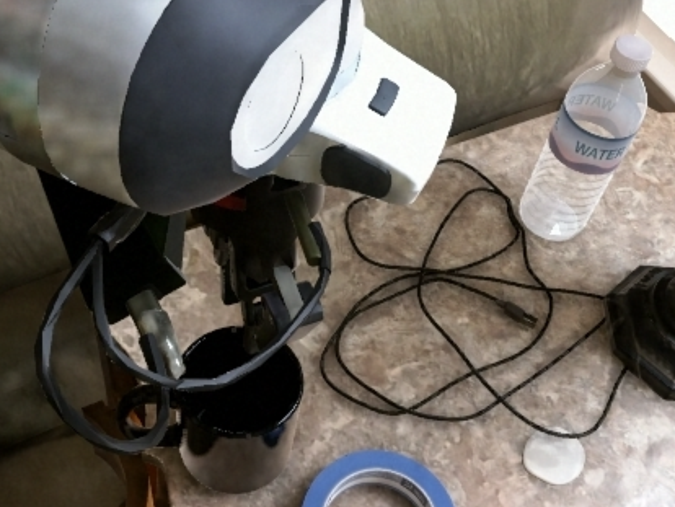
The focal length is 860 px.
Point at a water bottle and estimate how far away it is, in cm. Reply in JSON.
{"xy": [592, 147], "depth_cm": 67.7}
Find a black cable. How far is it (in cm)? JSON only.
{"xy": [506, 307], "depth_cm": 71.7}
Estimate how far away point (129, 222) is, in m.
0.316
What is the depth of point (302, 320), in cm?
34.7
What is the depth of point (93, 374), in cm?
113.4
